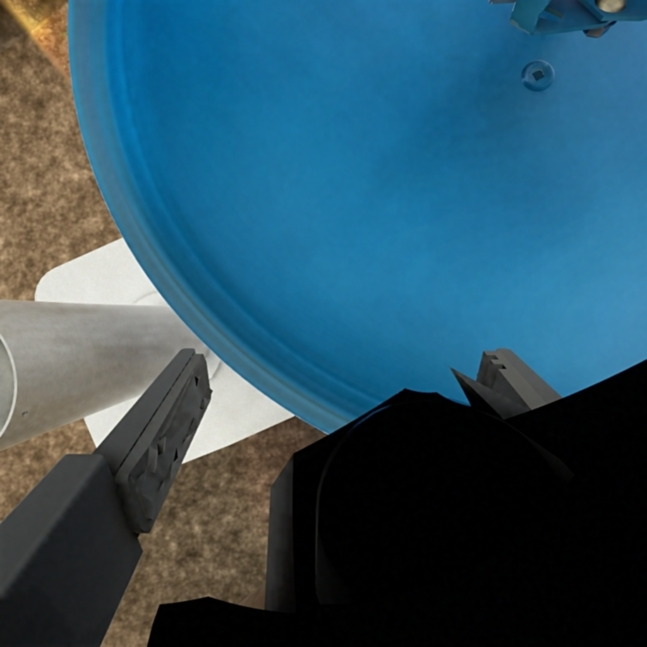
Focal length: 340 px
> How much space is there between your fingertips and the spot at pixel column 363, row 220?
around 153 mm
> my fingertips and the spot at pixel column 584, row 24, less than 100 mm apart? Yes or no?
no
> What is the two-direction offset between the gripper axis and the spot at pixel column 423, row 151?
right: 57 mm; up: 53 mm
> how far forward along the gripper's pointing direction is the spot at pixel column 423, row 151 relative to the finger tips
around 164 mm
